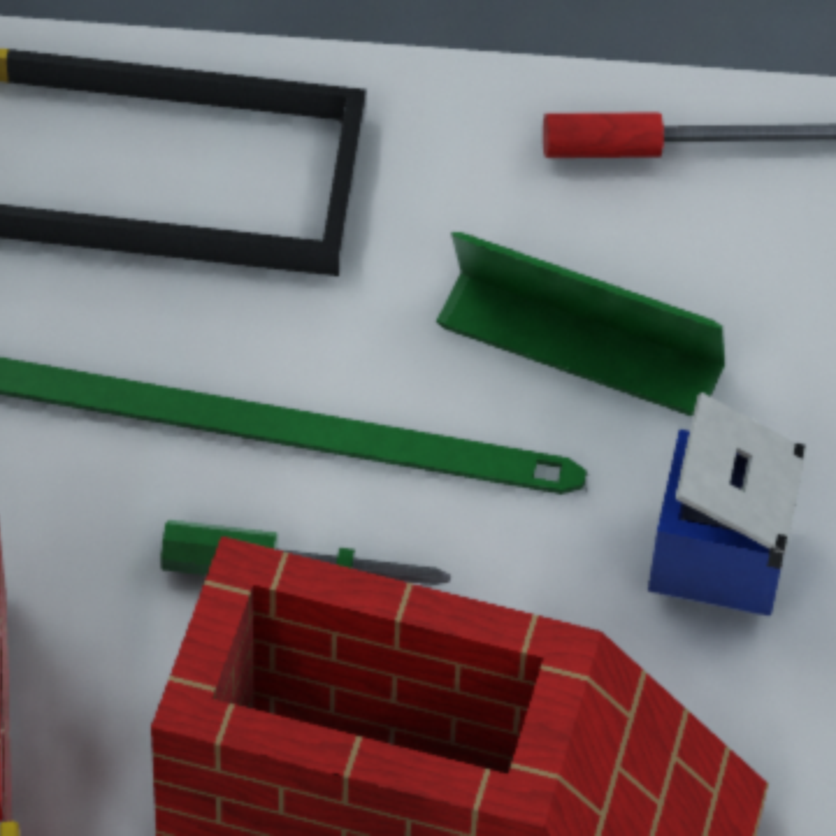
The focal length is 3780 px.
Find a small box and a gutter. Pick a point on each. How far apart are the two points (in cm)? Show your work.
Small box: at (732, 481), depth ≈ 125.9 cm
Gutter: at (656, 356), depth ≈ 131.8 cm
Difference in the image plane ≈ 4.9 cm
Depth difference = 131.8 - 125.9 = 5.9 cm
Total distance = √(difference in the image plane² + depth difference²) = √(4.9² + 5.9²) = 7.7 cm
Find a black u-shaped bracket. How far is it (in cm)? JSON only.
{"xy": [5, 226], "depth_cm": 133.2}
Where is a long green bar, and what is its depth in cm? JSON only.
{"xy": [161, 405], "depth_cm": 129.4}
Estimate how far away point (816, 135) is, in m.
1.375
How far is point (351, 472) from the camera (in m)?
1.287
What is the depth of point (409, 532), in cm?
127.4
